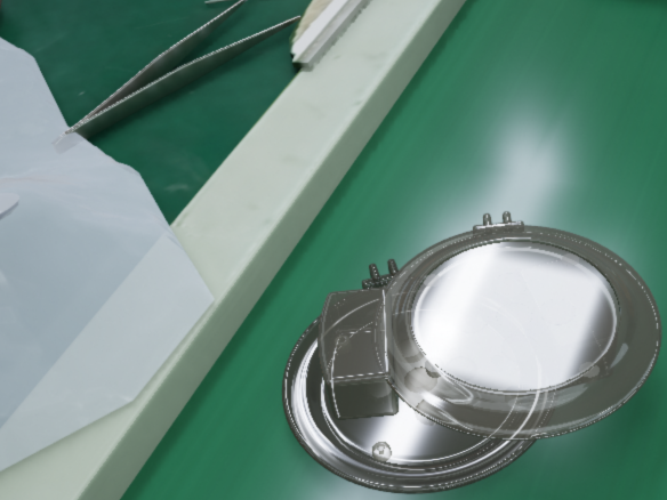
Input: Which is nearer to the camera, would you say: the grey-brown metallic component at [516, 333] or the elongated strip?
Output: the grey-brown metallic component
Input: Could you tell me the width of the grey-brown metallic component at [516, 333]? Use cm.
Output: around 11 cm
Input: How far is the metal tweezers from me, looking through this camera? Use cm.
Output: around 40 cm
Input: For the log: distance between the grey-brown metallic component at [516, 333] and the elongated strip at [320, 15]? Use cm.
Output: around 23 cm
